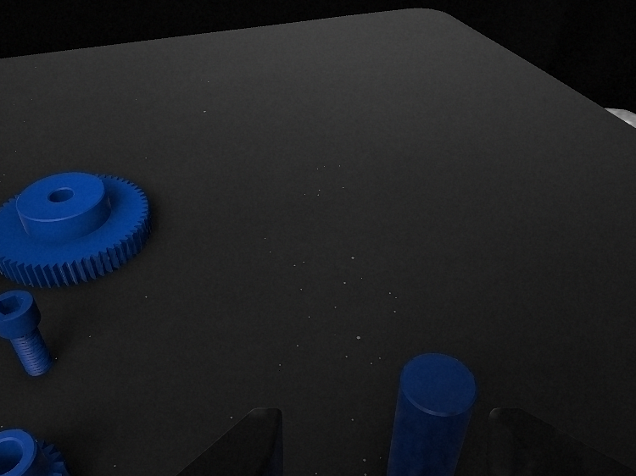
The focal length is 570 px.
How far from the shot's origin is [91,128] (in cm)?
31.0

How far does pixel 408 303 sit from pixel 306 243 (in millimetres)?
51

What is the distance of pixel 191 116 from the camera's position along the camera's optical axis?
1.050ft

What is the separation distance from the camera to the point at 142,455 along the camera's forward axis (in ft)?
0.531

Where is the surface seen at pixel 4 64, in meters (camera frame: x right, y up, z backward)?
(-0.206, 0.114, -0.377)

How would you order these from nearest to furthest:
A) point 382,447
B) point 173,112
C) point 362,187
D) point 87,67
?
point 382,447, point 362,187, point 173,112, point 87,67

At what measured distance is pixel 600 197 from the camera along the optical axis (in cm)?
25.8

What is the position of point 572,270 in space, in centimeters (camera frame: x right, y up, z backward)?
(9.8, -1.3, -22.1)

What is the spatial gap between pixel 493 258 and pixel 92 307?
0.500 feet

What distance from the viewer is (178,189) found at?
0.264 m

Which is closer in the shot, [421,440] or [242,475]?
[242,475]

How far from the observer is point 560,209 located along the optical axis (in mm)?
251

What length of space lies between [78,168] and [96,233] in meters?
0.070

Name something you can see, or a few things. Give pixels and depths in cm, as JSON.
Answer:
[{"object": "blue peg", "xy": [445, 408], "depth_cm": 11.6}, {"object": "blue small cylindrical fastener", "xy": [19, 314], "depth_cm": 16.5}, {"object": "blue large disc", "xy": [45, 229], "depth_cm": 21.5}]

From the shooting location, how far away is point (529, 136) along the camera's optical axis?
30.1cm

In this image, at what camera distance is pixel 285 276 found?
21.9cm

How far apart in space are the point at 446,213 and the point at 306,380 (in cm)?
10.6

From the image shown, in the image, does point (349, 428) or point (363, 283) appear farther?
point (363, 283)
